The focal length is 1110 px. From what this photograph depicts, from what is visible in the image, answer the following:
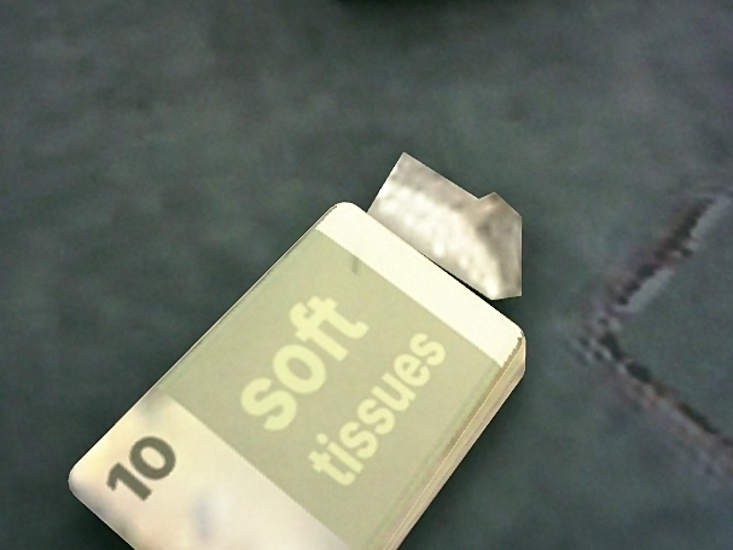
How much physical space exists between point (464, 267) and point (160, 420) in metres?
0.071

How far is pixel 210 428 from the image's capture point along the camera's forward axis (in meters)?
0.203

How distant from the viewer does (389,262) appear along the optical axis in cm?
22.0

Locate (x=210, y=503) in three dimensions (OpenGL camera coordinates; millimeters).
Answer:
(-28, -41, -197)

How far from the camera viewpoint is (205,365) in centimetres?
20.8

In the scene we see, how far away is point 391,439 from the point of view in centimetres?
20.5

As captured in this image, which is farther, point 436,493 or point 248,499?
point 436,493

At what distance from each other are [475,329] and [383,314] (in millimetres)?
18

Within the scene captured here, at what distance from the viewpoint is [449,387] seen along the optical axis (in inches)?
8.27

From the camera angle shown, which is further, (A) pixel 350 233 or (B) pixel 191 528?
(A) pixel 350 233

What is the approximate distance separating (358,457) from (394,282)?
0.036 m

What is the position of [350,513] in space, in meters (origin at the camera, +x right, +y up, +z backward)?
(-0.003, -0.043, -0.199)

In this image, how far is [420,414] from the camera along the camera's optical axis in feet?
0.680

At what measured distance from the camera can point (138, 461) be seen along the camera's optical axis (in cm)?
19.9

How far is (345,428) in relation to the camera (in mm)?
205

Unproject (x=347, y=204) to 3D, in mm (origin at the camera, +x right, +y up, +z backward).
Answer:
(-4, 14, -226)

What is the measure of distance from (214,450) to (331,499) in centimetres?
2.3

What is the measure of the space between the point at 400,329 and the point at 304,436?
2.8 cm

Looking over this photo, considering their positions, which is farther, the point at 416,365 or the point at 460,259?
the point at 460,259

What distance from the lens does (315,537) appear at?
0.643 feet

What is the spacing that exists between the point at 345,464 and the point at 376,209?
0.193 feet
